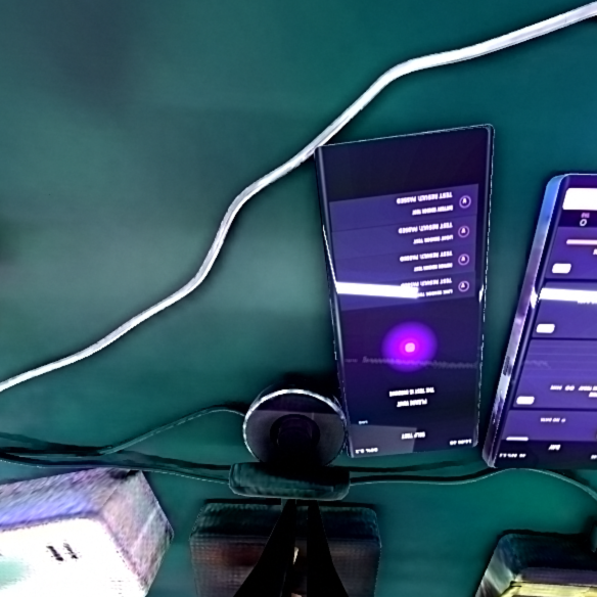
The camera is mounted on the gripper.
Give me the depth of the dark cable at <15, 459>. Answer in a sentence.
The camera's distance to the dark cable at <15, 459> comes out to 16.3cm.
How far into the scene is the smartphone at <397, 373>, counting from the camera? Answer in a sentence.
The photo places the smartphone at <397, 373> at a depth of 12.7cm.
distance from camera to the black round charging dock at <277, 430>? Answer in a sentence.
The depth at the black round charging dock at <277, 430> is 13.9cm.
Guess how far the point at <219, 423> is from the lens. Answer in a sentence.
From the viewpoint of this photo, the point at <219, 423> is 15.9cm away.
What's the camera depth reading for the point at <419, 104>? Tell me briefly.
The depth of the point at <419, 104> is 10.2cm.
Camera distance of the point at <368, 331>? Tell me briefly.
From the lens, the point at <368, 331> is about 12.3cm away.
